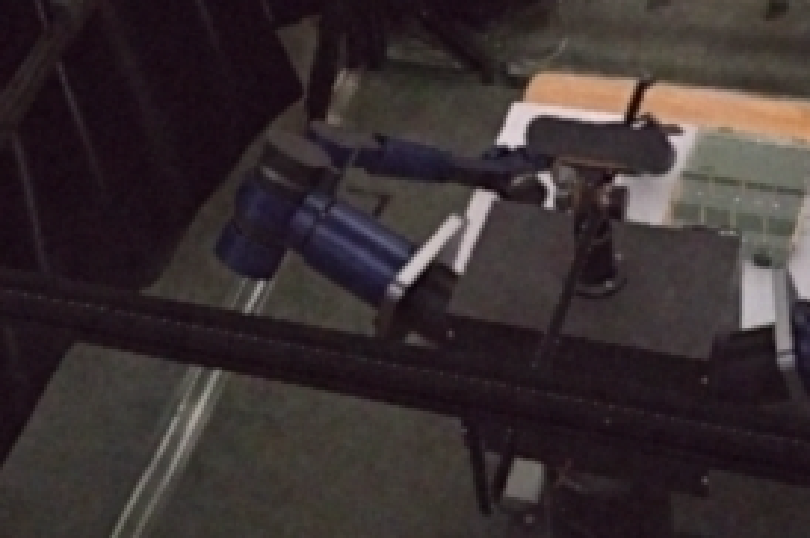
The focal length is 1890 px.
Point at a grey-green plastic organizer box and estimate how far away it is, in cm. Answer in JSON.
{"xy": [773, 187], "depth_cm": 287.2}
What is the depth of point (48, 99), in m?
3.370
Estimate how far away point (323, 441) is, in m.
3.592
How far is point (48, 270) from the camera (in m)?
3.632
